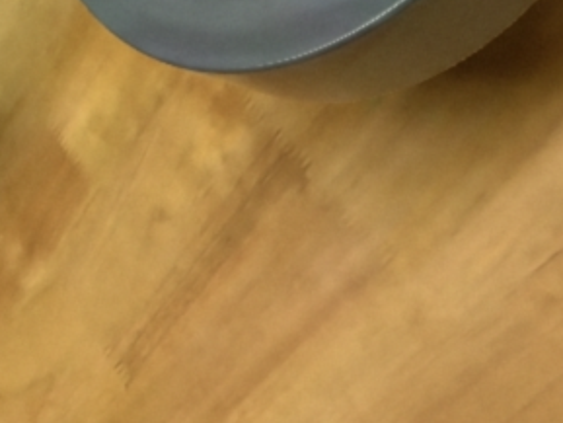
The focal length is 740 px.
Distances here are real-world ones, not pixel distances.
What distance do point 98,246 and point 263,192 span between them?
92mm

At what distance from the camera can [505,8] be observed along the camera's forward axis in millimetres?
170

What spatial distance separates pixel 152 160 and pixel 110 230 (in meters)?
0.040

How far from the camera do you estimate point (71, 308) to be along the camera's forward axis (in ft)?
1.133

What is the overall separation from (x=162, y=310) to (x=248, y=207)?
63 millimetres

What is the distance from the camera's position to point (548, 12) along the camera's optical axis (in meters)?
0.243

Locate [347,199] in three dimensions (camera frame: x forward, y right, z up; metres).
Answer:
(0.275, 0.024, 0.004)

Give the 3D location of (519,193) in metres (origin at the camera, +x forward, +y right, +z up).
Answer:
(0.245, 0.077, 0.005)

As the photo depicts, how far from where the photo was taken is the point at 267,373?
0.290 m

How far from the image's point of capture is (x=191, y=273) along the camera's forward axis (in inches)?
12.21

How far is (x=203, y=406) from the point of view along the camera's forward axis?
305 mm

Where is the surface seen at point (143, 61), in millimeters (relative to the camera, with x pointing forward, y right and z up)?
(326, -61, 65)

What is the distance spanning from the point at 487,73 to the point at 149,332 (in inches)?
6.91

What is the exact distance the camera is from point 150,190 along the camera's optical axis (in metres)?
0.322

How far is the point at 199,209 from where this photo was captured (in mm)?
309

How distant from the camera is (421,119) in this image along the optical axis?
262mm
